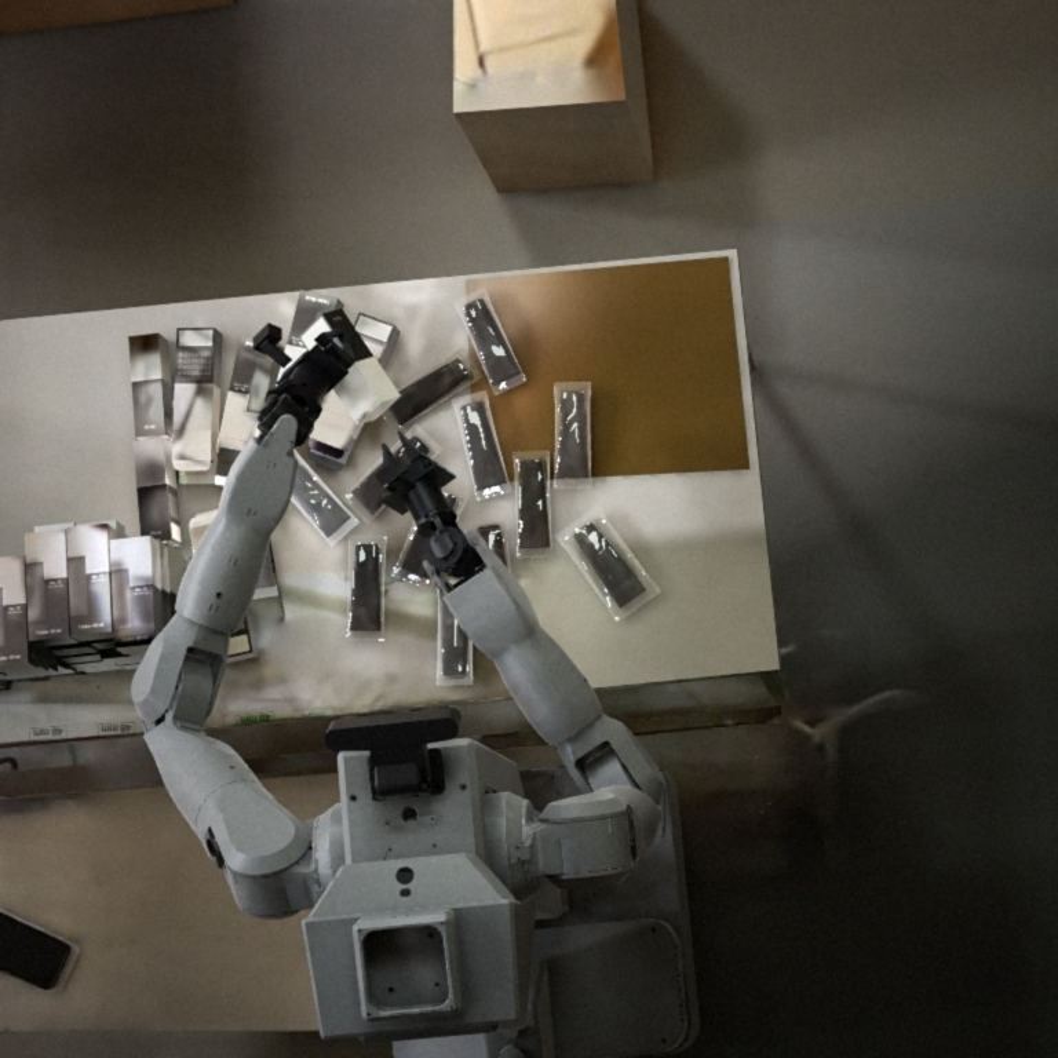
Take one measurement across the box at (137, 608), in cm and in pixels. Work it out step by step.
Physical size ≈ 17.3 cm
Endpoints: (134, 537), (139, 652)
Size in pixels = √((139 − 134)² + (652 − 537)²) = 115 px
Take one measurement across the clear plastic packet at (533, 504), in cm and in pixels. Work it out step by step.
Physical size ≈ 16.8 cm
Endpoints: (531, 450), (535, 557)
Size in pixels = √((535 − 531)² + (557 − 450)²) = 107 px
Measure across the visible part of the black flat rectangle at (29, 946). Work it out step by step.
Physical size ≈ 8.5 cm
Endpoints: (15, 976), (37, 930)
Size in pixels = √((37 − 15)² + (976 − 930)²) = 51 px
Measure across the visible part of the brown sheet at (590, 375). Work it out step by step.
Physical size ≈ 42.8 cm
Endpoints: (469, 386), (739, 362)
Size in pixels = √((739 − 469)² + (386 − 362)²) = 271 px
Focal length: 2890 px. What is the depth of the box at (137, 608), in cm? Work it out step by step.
Distance = focal length × physical size / size in pixels = 2890 × 17.3 / 115 = 434.8 cm
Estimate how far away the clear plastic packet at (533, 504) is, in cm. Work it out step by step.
Distance = focal length × physical size / size in pixels = 2890 × 16.8 / 107 = 453.8 cm
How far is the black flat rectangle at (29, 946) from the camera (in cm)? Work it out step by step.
Distance = focal length × physical size / size in pixels = 2890 × 8.5 / 51 = 481.7 cm
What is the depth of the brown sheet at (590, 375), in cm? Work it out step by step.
Distance = focal length × physical size / size in pixels = 2890 × 42.8 / 271 = 456.4 cm
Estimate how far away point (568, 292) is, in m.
4.582
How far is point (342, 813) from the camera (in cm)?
382.6
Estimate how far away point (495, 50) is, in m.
4.888
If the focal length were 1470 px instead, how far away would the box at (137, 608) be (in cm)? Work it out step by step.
Distance = focal length × physical size / size in pixels = 1470 × 17.3 / 115 = 221.1 cm
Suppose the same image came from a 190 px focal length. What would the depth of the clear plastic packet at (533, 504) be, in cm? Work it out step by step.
Distance = focal length × physical size / size in pixels = 190 × 16.8 / 107 = 29.8 cm
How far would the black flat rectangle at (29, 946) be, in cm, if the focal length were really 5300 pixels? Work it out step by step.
Distance = focal length × physical size / size in pixels = 5300 × 8.5 / 51 = 883.3 cm
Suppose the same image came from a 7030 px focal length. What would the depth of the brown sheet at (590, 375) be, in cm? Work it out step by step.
Distance = focal length × physical size / size in pixels = 7030 × 42.8 / 271 = 1110.3 cm
